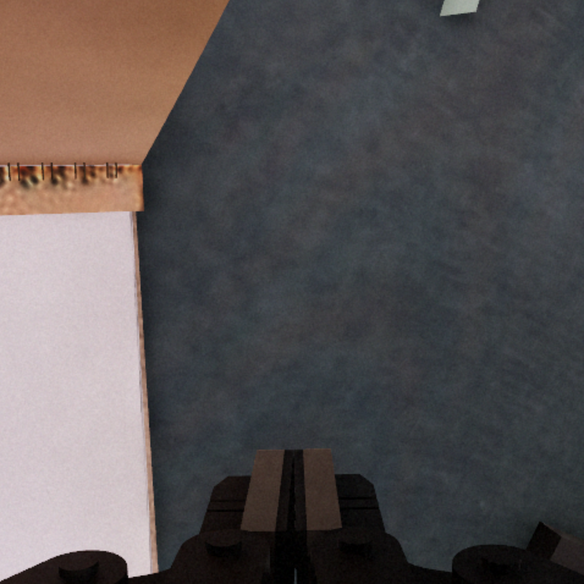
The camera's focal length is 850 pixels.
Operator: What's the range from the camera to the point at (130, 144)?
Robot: It's roughly 9.2 in from the lens.
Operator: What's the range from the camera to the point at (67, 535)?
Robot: It's roughly 10.6 in from the lens.
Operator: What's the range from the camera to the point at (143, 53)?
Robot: It's roughly 6.7 in from the lens.
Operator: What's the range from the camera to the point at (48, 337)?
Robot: It's roughly 10.2 in from the lens.
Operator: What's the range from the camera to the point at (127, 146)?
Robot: It's roughly 9.3 in from the lens.
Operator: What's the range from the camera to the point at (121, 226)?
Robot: It's roughly 10.2 in from the lens.
